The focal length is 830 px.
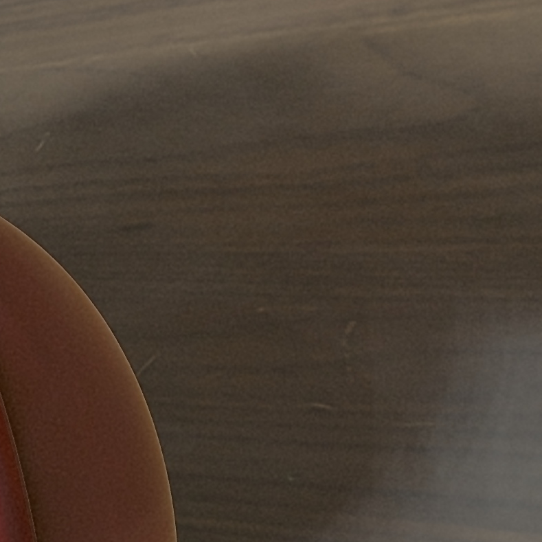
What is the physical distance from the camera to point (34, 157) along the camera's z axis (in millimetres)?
298

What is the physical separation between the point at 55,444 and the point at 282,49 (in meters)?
0.18

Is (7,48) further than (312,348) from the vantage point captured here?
Yes

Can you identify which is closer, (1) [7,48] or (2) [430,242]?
(2) [430,242]

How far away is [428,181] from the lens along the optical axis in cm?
24.0

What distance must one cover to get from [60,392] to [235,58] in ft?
0.57

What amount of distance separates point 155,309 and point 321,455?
7.4 cm

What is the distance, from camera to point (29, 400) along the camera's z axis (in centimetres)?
10.9

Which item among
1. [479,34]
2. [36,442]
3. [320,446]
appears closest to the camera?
[36,442]

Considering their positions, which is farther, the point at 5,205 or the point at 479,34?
the point at 5,205

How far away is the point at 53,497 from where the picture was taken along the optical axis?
10.6cm

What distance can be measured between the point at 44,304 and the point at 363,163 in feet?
0.47

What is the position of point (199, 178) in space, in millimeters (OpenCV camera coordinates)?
(-23, -30, 271)

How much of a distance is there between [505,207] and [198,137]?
10.1 cm

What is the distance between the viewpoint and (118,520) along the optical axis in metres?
0.12

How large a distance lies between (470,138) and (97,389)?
0.15 m

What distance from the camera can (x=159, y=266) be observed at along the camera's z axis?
10.94 inches

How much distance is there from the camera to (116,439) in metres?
0.12

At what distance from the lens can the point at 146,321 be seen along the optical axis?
28.0 centimetres

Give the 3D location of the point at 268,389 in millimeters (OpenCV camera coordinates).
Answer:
(-1, 38, 263)

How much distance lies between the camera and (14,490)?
0.306ft

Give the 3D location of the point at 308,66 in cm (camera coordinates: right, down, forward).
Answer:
(1.1, -6.3, 25.5)

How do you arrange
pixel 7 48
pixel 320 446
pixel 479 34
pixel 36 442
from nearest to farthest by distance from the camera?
1. pixel 36 442
2. pixel 479 34
3. pixel 320 446
4. pixel 7 48
